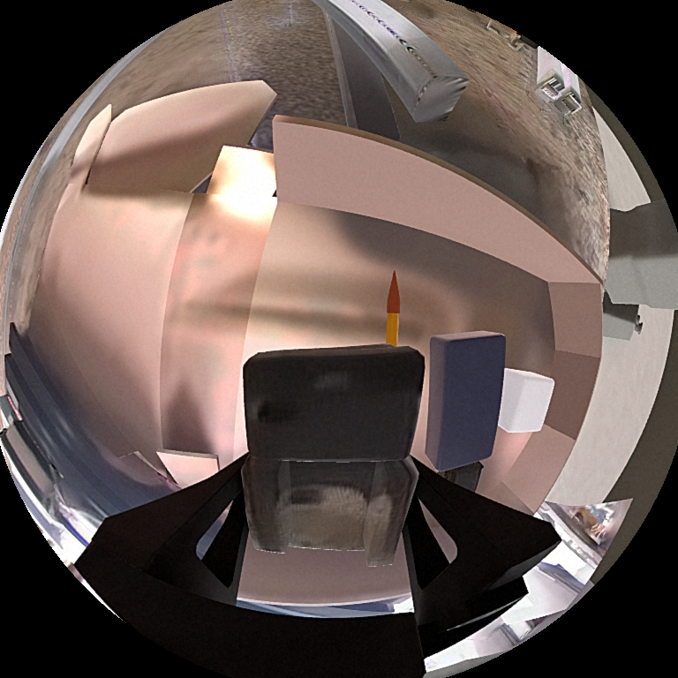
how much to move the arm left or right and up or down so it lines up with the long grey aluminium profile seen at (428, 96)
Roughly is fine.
5 cm right, 18 cm up
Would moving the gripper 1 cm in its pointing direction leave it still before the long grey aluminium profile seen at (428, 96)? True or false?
true
